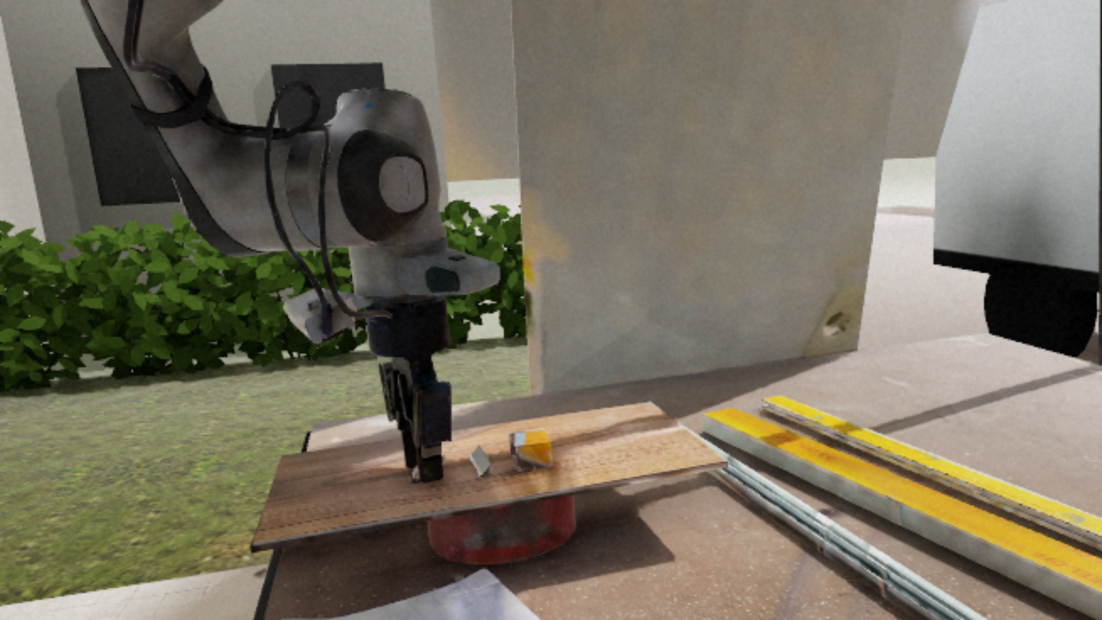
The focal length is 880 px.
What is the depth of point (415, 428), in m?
0.797
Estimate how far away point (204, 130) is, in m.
0.674
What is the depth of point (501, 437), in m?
0.970
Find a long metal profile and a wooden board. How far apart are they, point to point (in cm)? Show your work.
Long metal profile: at (861, 560), depth ≈ 80.3 cm
Wooden board: at (363, 492), depth ≈ 82.9 cm
Gap in the image plane ≈ 46.6 cm
Depth gap = 82.9 − 80.3 = 2.6 cm
Total distance = √(gap in the image plane² + depth gap²) = √(46.6² + 2.6²) = 46.7 cm
